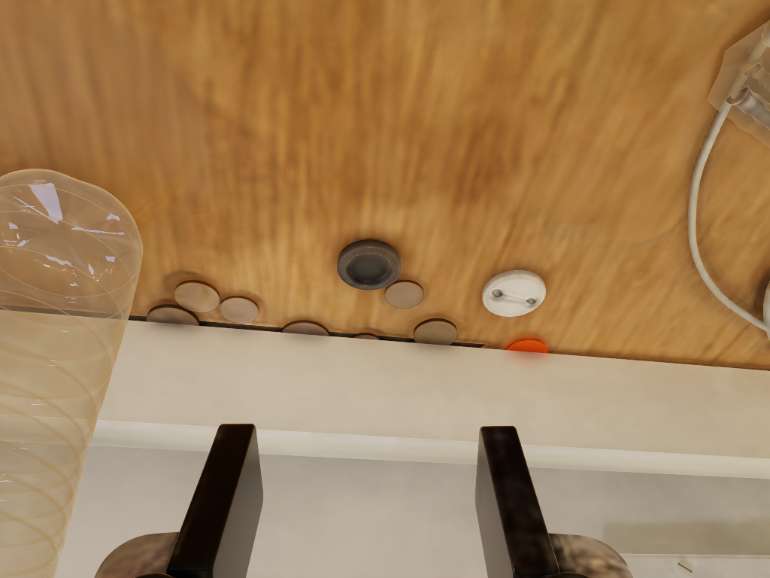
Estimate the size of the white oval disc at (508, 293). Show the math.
Real size ~ 2.8 cm
Endpoints: (482, 293), (545, 293)
Size in pixels = 545 - 482 = 63 px
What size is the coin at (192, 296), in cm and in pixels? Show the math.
Real size ~ 2.0 cm
Endpoints: (173, 296), (220, 296)
Size in pixels = 220 - 173 = 47 px
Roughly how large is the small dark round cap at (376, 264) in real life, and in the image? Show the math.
Real size ~ 2.7 cm
Endpoints: (336, 264), (401, 264)
Size in pixels = 401 - 336 = 65 px
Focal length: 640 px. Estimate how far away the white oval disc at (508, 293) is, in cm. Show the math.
Distance = focal length * real size / size in pixels = 640 * 2.8 / 63 = 28.4 cm
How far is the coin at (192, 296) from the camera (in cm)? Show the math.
Distance = focal length * real size / size in pixels = 640 * 2.0 / 47 = 27.2 cm
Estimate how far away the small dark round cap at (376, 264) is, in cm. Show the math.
Distance = focal length * real size / size in pixels = 640 * 2.7 / 65 = 26.6 cm
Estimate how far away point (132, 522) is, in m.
0.26
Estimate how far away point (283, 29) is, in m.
0.20
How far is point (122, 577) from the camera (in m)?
0.10
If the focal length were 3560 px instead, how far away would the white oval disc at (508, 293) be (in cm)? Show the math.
Distance = focal length * real size / size in pixels = 3560 * 2.8 / 63 = 158.2 cm
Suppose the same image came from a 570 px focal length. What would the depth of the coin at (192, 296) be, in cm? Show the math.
Distance = focal length * real size / size in pixels = 570 * 2.0 / 47 = 24.3 cm
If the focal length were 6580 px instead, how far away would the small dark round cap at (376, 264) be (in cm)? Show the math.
Distance = focal length * real size / size in pixels = 6580 * 2.7 / 65 = 273.3 cm
